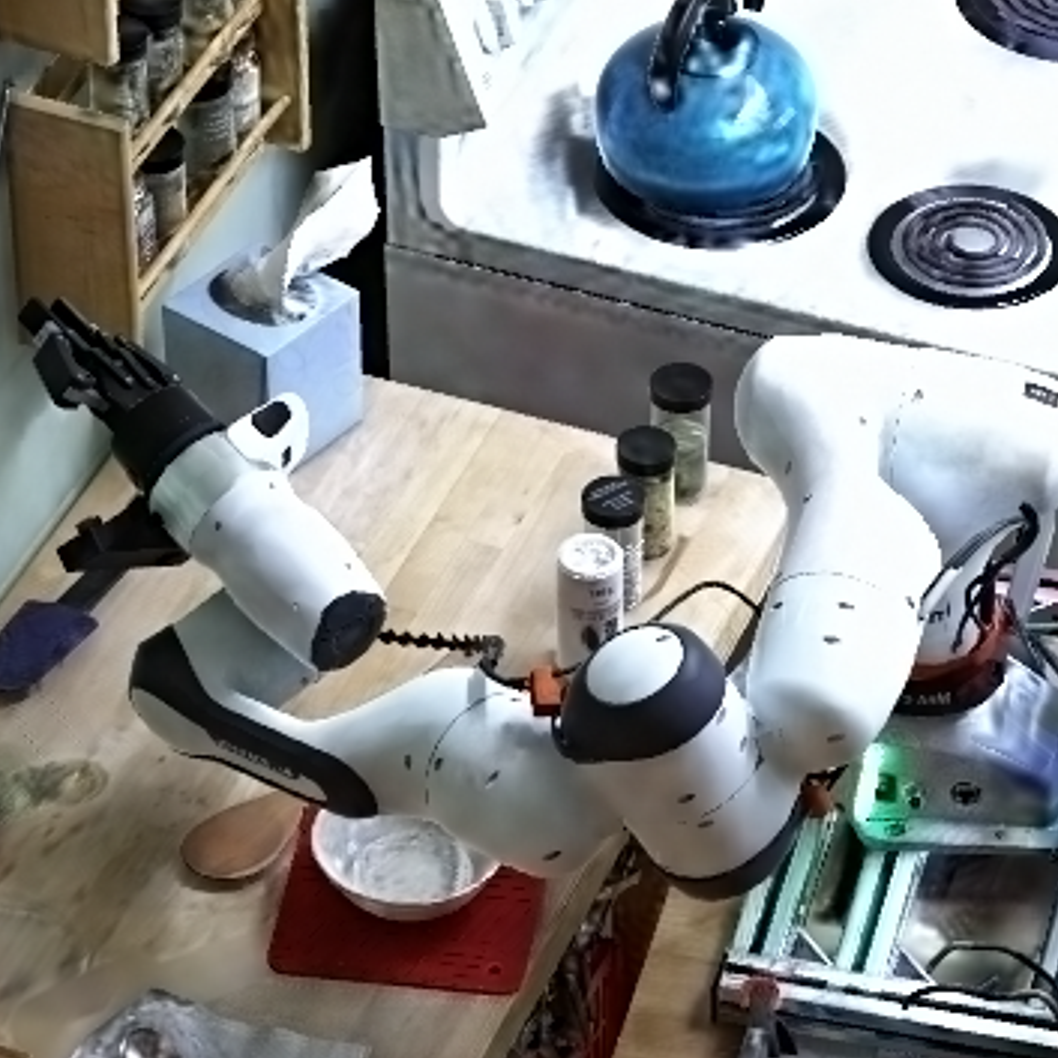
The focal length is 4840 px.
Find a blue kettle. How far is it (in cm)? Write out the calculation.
Location: (684, 133)
Edge pixels: (638, 31), (806, 158)
Size in the image = √((806 - 638)² + (158 - 31)²) = 211 px
Real size ≈ 18.3 cm
Distance = focal length · real size / size in the image = 4840 · 18.3 / 211 = 419.8 cm
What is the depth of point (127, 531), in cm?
347.3
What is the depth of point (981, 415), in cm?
339.6
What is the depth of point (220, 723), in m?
3.427
